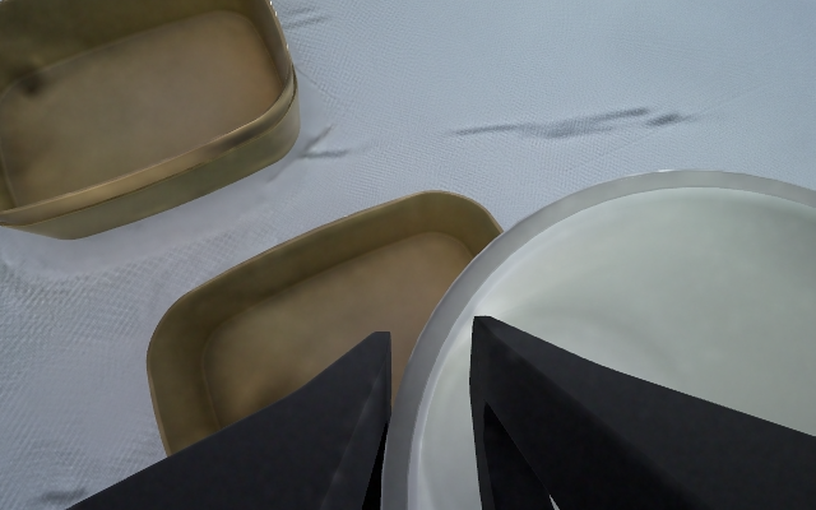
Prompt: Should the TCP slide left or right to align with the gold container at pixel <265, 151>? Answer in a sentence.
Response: For alignment with the gold container at pixel <265, 151>, the direction of travel is left.

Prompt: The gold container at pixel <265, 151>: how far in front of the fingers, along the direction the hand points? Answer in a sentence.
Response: Moving straight along its axis, the tool tip reaches the level of the gold container at pixel <265, 151> after 19.3 cm.

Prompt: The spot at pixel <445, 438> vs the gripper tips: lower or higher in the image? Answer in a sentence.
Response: The spot at pixel <445, 438> is lower in the image.

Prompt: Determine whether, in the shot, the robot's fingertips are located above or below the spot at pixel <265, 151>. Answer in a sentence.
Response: In the shot, the robot's fingertips are below the spot at pixel <265, 151>.

